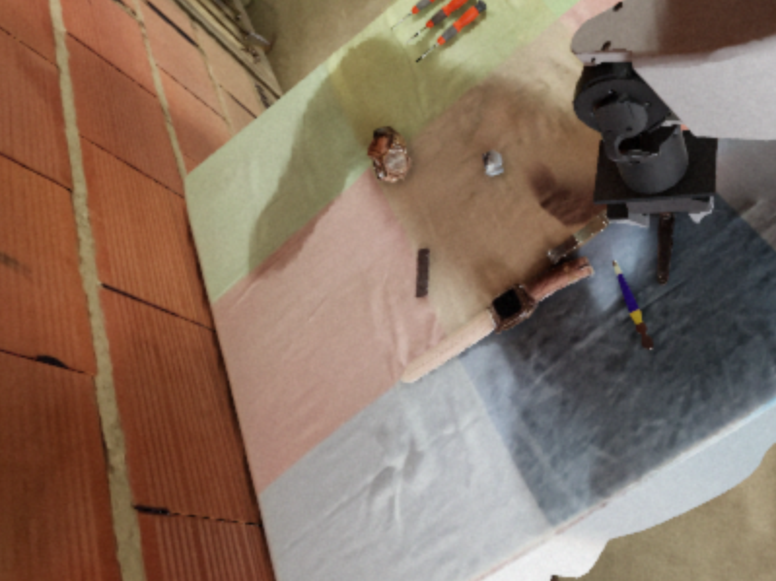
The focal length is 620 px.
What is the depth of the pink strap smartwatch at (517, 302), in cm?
69.9
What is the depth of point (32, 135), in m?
0.832
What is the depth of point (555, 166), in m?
0.732
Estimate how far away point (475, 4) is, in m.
0.897
